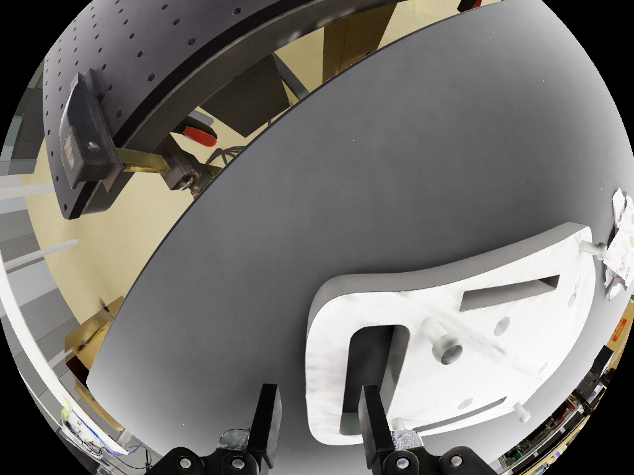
Operator: How far off is the white board @ (x=497, y=330) from whoever took this picture? Use centimetres.
Robot: 9.3 centimetres
Operator: How far from the camera would you say pixel (x=456, y=281) is? Use centimetres.
Robot: 8.5 centimetres
Operator: what depth is pixel (x=236, y=359) at
Use centimetres.
Robot: 11.9 centimetres
Operator: Compared to pixel (x=463, y=106), how much farther from the lens is pixel (x=169, y=441)? Use centimetres.
Robot: 7.0 centimetres
Operator: Is it pixel (x=305, y=456) or pixel (x=265, y=165) that's closer to the camera?
Robot: pixel (x=265, y=165)
Operator: distance camera pixel (x=415, y=244)
Use centimetres.
Robot: 10.4 centimetres
Operator: Roughly how far is the white board @ (x=497, y=330) from pixel (x=236, y=359) in the actual scene? Use centimetres.
Robot: 15.8 centimetres
